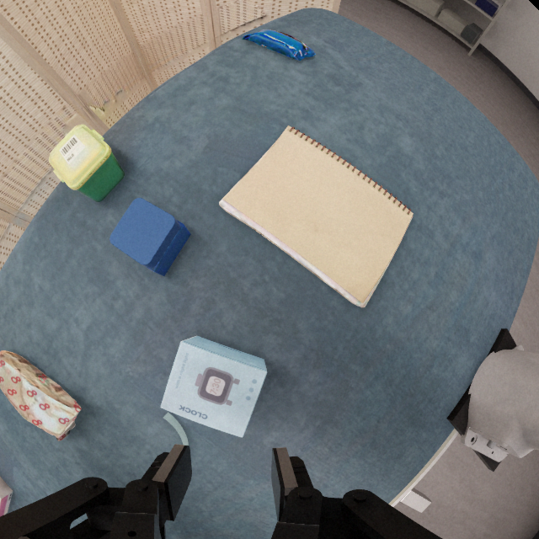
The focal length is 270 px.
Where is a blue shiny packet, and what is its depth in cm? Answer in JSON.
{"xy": [280, 45], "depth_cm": 34.9}
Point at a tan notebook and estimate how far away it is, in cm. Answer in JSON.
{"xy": [337, 209], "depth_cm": 31.3}
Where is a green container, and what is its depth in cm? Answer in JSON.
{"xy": [99, 177], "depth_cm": 28.6}
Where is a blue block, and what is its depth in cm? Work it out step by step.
Location: (140, 232)
Edges: (134, 260), (165, 211)
Apparent size = sqrt((165 - 134)^2 + (260 - 211)^2) = 58 px
Real size: about 5.9 cm
Distance = focal length * real size / apparent size = 270 * 5.9 / 58 = 27.5 cm
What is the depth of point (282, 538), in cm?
4.7
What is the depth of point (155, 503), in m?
0.064
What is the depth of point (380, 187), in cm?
31.6
